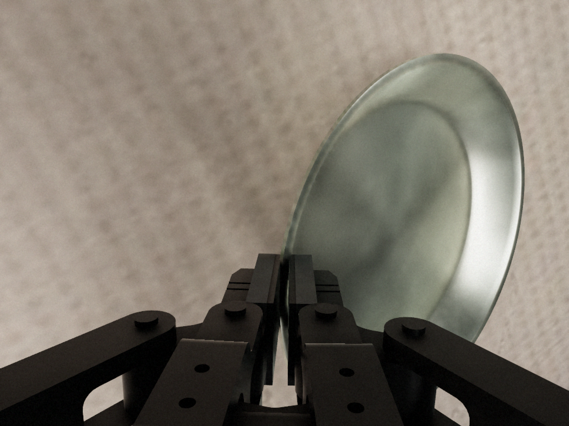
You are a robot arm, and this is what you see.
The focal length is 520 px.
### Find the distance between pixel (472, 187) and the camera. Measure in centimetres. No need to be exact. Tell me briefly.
Looks like 23 centimetres.

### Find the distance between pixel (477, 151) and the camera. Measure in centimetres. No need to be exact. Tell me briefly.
Looks like 22 centimetres.

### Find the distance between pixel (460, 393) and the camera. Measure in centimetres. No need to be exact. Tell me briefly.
Looks like 9 centimetres.

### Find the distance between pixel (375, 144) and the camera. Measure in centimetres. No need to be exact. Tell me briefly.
Looks like 19 centimetres.

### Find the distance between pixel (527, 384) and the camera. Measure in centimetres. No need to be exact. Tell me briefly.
Looks like 9 centimetres.

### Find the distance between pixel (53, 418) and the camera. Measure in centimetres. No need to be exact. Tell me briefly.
Looks like 9 centimetres.

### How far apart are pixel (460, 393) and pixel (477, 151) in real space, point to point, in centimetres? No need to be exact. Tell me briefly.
Best guess: 15 centimetres.

